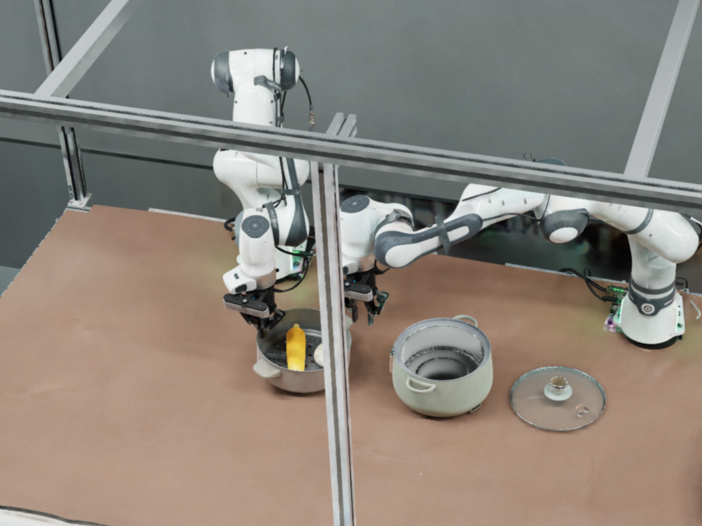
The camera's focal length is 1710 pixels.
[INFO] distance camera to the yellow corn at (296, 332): 4.44 meters
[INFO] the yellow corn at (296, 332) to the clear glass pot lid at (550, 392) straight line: 0.68 meters
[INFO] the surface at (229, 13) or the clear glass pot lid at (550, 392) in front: the clear glass pot lid at (550, 392)
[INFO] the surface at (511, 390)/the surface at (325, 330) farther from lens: the surface at (511, 390)
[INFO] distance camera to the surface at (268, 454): 4.20 meters
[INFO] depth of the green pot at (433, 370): 4.34 meters
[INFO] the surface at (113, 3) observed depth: 3.62 meters
